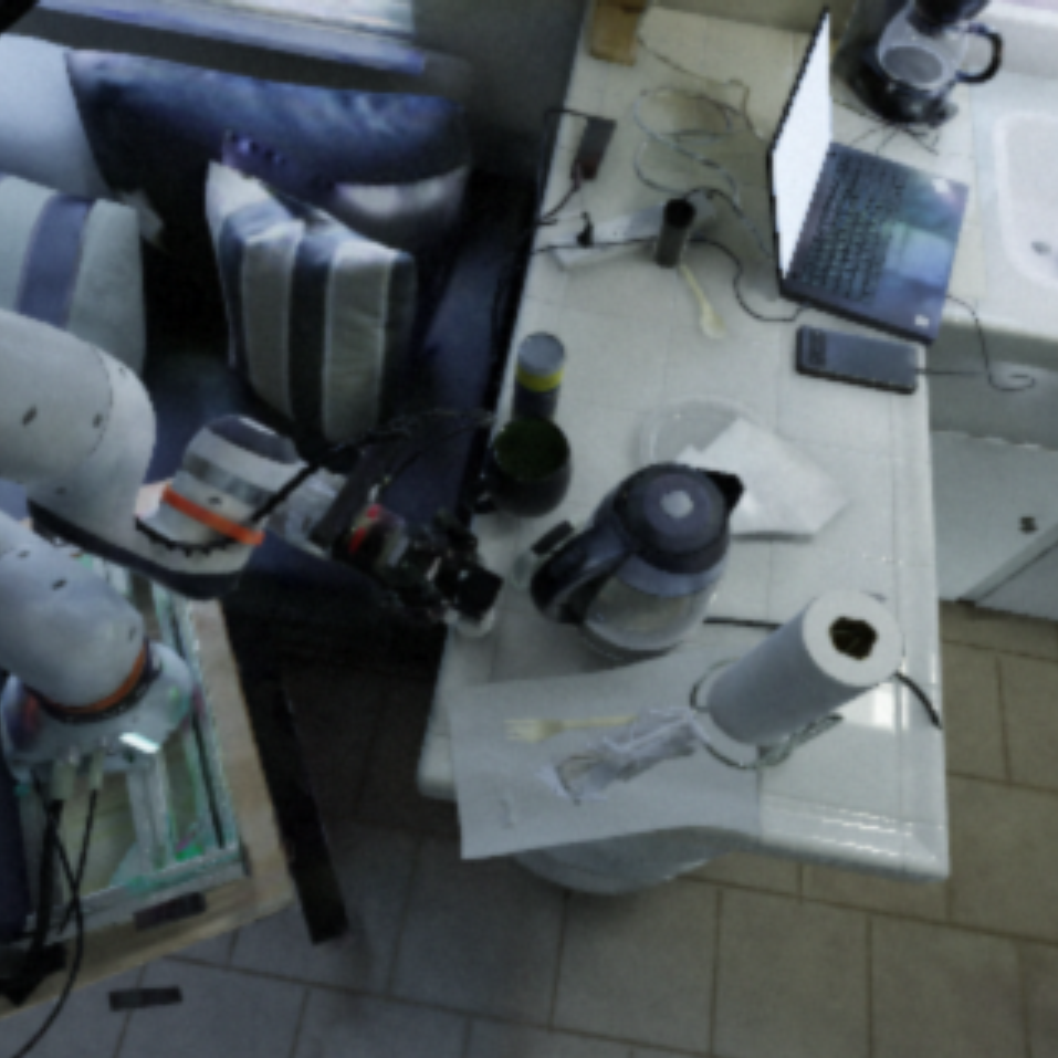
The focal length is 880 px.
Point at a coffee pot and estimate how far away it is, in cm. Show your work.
Location: (900, 54)
Edges: (882, 35), (997, 70)
Apparent size = sqrt((997 - 882)^2 + (70 - 35)^2) = 120 px
Physical size ≈ 18.3 cm
Depth = focal length * physical size / apparent size = 880 * 18.3 / 120 = 134.2 cm
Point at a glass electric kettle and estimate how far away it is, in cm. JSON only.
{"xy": [661, 548], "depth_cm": 80.2}
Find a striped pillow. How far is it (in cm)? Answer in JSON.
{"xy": [336, 359], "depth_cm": 148.5}
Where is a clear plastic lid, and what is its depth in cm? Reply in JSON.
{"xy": [698, 416], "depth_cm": 116.0}
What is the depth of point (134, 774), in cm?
106.5
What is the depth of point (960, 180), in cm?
140.3
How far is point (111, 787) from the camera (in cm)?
109.3
